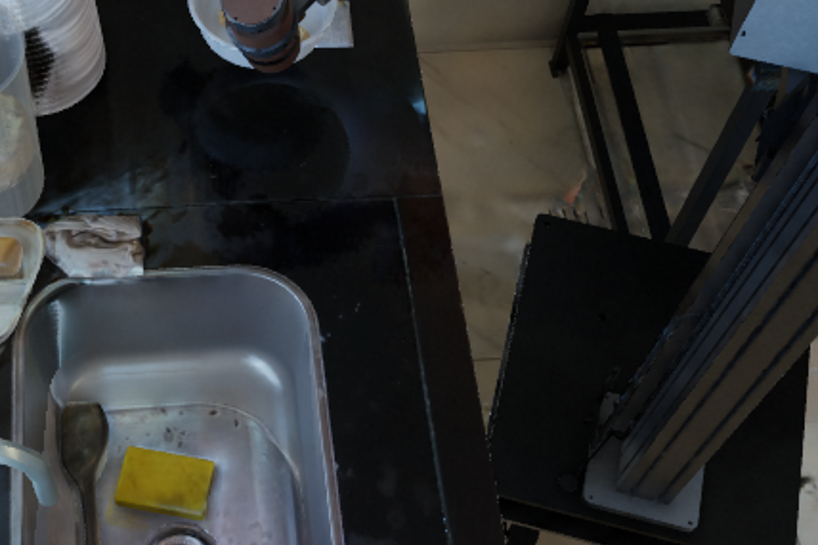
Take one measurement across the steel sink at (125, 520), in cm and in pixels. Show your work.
True size ≈ 34.8 cm
Opposite edges: (9, 530), (339, 503)
Size in the image = √((339 - 9)² + (530 - 503)²) = 331 px
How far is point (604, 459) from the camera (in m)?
1.86
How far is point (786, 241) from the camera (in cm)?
128.3
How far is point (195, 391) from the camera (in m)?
1.57
